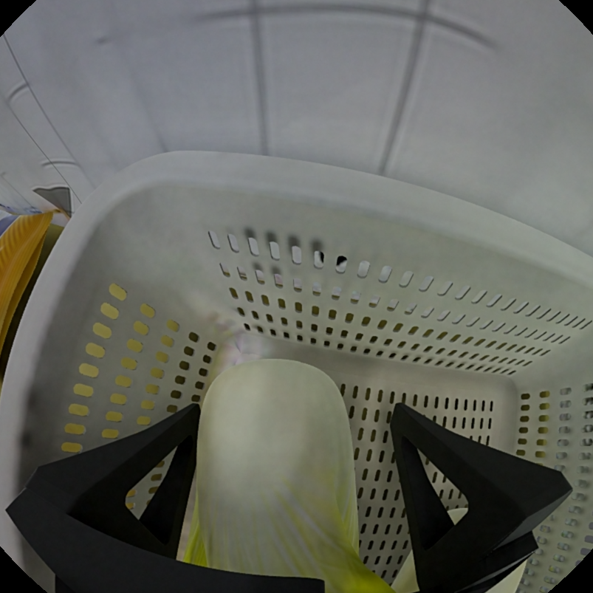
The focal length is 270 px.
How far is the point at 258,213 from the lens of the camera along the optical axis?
0.076 meters

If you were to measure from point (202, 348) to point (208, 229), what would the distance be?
7.4 cm

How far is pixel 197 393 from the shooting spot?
0.437 feet

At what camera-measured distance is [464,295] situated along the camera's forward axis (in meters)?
0.082

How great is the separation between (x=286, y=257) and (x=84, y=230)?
0.069 meters

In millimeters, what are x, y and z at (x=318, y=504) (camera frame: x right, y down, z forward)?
(7, 67, 69)

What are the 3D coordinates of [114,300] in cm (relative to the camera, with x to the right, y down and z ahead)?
(-6.6, 0.2, 8.2)

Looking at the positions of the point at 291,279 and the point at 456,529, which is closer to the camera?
the point at 456,529

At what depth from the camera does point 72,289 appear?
0.208 ft

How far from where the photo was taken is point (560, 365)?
10.0 cm

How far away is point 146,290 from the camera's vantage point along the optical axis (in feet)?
0.317

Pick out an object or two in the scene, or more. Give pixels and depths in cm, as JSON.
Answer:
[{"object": "white storage basket", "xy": [154, 244], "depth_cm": 9.0}]

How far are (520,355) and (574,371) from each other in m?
0.041

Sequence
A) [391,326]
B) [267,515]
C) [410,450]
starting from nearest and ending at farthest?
[267,515] → [410,450] → [391,326]

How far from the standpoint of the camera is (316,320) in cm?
12.3

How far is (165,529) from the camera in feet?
0.210

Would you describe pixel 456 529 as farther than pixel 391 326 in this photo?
No
